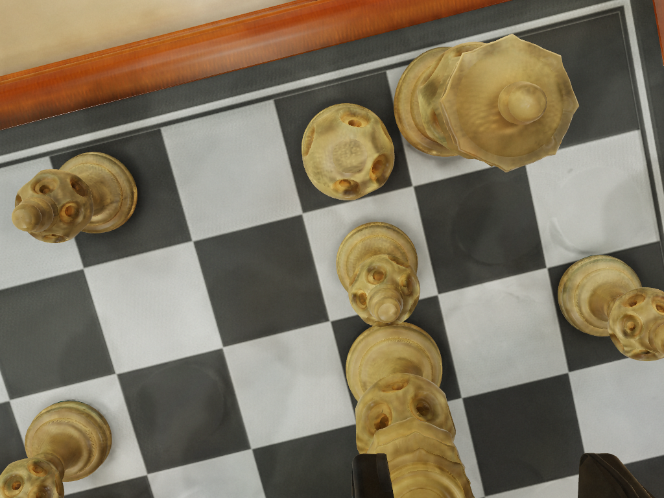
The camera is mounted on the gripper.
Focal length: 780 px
Now find how far the light wooden chess pawn @ column 605, row 291 is from pixel column 557, row 321.
2.5cm.
Now find how far pixel column 458, row 361 is from pixel column 59, row 118.
16.3cm.
Now find how far pixel column 390, row 238 is from pixel column 193, row 471.
11.3cm.
Now find how far pixel column 623, row 484 is from pixel column 619, row 85.
16.2cm.
hey which is further back, pixel column 193, row 471 or pixel column 623, row 484
Pixel column 193, row 471.
